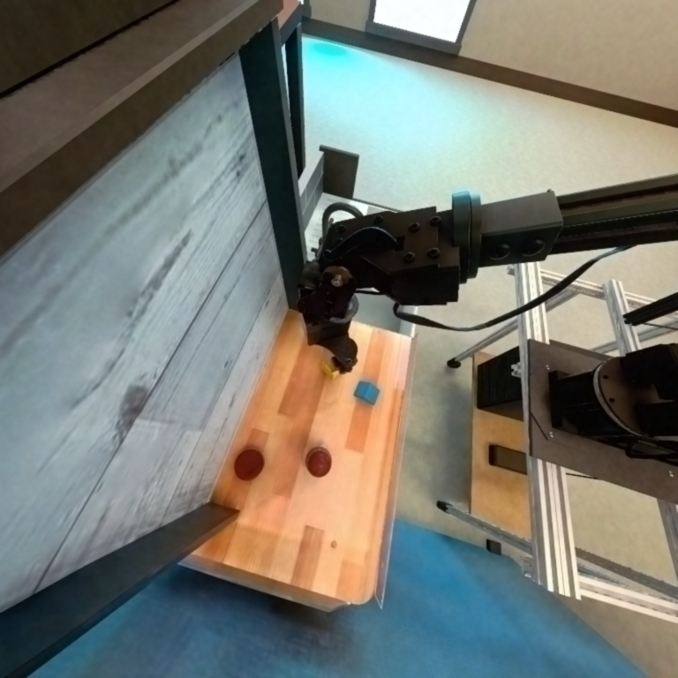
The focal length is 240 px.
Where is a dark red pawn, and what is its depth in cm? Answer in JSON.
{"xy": [321, 462], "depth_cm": 28.9}
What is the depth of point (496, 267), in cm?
130.1
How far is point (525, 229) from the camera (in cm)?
11.3
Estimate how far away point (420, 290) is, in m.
0.132
